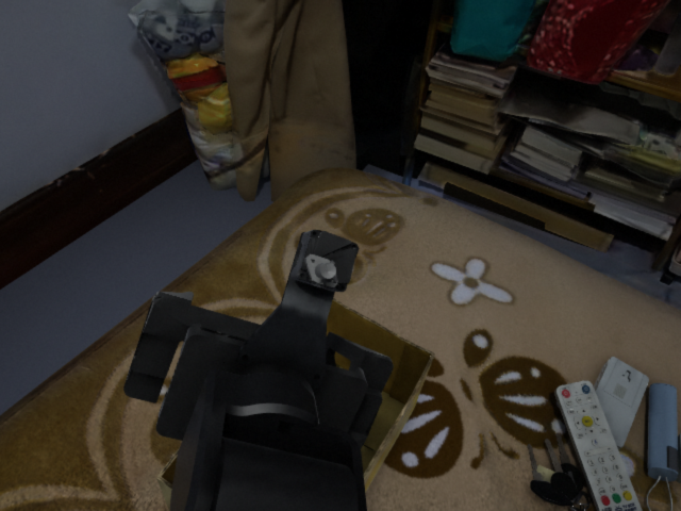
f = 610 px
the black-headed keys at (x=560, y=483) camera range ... 64 cm
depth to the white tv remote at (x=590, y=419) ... 66 cm
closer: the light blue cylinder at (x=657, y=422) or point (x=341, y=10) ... the light blue cylinder at (x=657, y=422)
